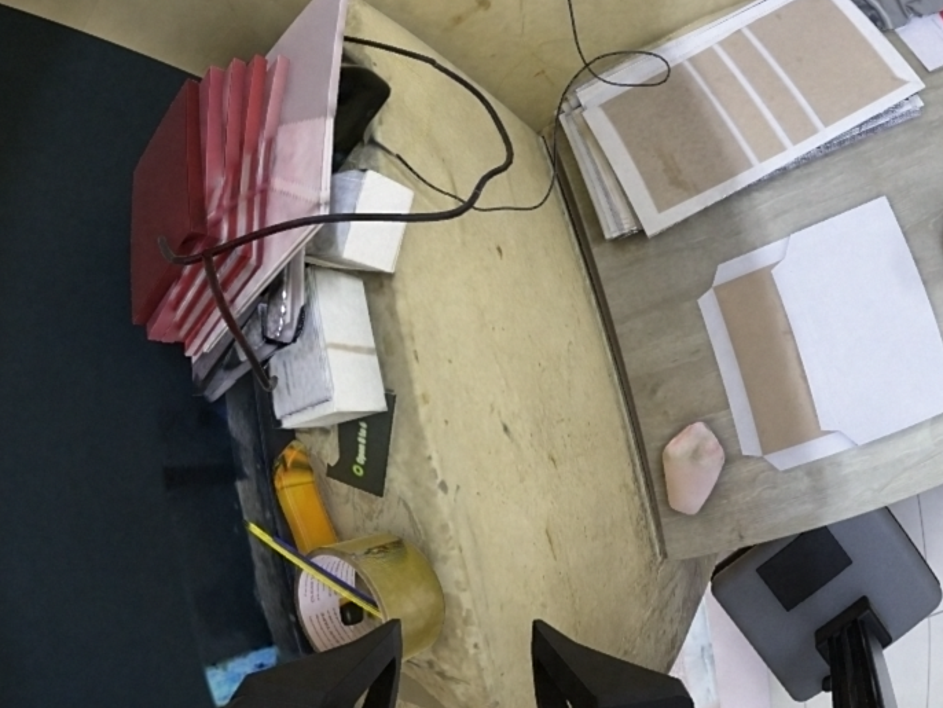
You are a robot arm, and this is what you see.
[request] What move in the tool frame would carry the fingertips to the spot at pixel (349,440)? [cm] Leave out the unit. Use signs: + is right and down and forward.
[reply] (-8.4, -2.2, 18.9)
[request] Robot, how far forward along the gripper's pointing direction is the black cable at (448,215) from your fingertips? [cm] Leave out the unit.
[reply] 10.3
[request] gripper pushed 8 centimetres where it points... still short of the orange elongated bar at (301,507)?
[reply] yep
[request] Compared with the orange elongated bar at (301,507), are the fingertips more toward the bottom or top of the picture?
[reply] bottom
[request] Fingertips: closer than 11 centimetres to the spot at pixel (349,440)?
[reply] nope
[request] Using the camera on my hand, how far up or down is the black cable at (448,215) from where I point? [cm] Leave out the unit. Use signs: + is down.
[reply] -15.7
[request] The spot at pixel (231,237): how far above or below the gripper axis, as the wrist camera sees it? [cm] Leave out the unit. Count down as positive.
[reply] -15.0
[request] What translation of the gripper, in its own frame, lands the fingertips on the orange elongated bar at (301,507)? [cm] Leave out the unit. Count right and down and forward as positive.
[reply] (-12.0, 2.7, 17.9)
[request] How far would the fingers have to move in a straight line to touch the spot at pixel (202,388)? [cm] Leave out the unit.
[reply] 27.5
